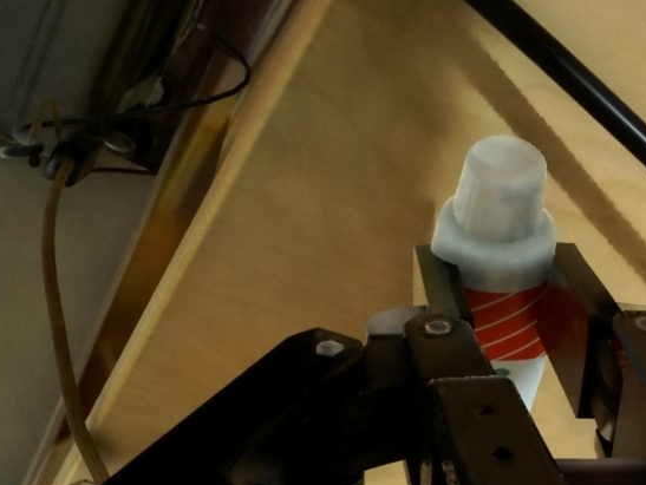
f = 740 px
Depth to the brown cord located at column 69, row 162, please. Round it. About 15 in.
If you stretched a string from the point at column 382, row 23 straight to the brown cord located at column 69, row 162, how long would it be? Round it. About 10 in.
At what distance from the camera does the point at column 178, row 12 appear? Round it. About 30 in.
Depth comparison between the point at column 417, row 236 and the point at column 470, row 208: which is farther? The point at column 417, row 236.
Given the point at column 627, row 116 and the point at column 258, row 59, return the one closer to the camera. The point at column 627, row 116.
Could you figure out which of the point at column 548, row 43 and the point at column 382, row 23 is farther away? The point at column 382, row 23.
